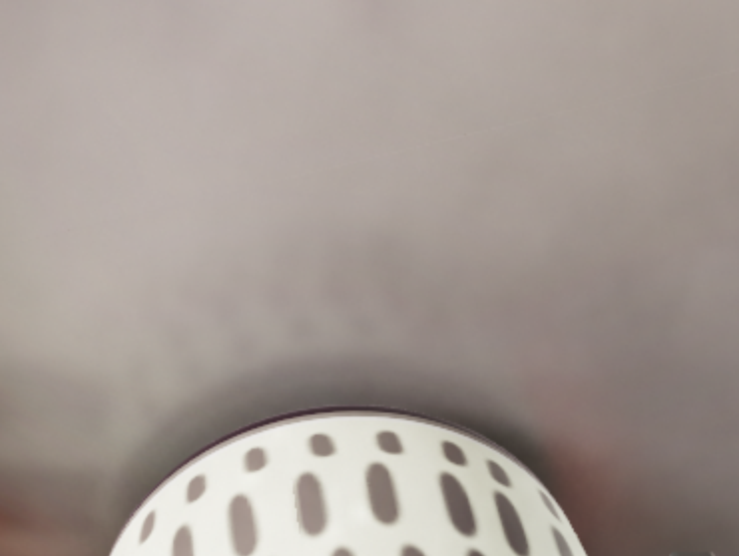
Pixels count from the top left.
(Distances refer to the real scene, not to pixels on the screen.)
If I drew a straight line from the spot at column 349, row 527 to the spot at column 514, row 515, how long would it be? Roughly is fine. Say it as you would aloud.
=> Three centimetres
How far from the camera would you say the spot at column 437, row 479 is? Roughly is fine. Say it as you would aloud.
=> Twenty-eight centimetres
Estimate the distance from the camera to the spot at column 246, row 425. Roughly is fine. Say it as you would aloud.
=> Thirty centimetres
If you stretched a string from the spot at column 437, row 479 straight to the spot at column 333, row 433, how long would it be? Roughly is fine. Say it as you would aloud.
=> Two centimetres
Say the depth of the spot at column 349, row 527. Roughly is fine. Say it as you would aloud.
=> Twenty-six centimetres
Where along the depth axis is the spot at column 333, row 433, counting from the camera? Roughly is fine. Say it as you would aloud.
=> Twenty-nine centimetres
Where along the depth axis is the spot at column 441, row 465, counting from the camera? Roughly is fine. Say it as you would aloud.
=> Twenty-eight centimetres
